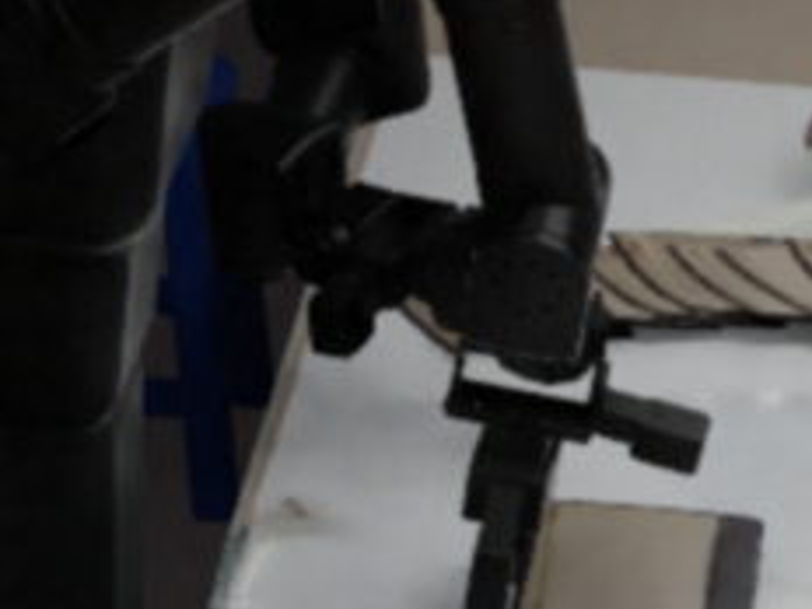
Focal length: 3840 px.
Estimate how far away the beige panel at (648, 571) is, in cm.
266.0
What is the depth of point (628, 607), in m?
2.602
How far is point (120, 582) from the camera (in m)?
2.785
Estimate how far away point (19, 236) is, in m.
2.555
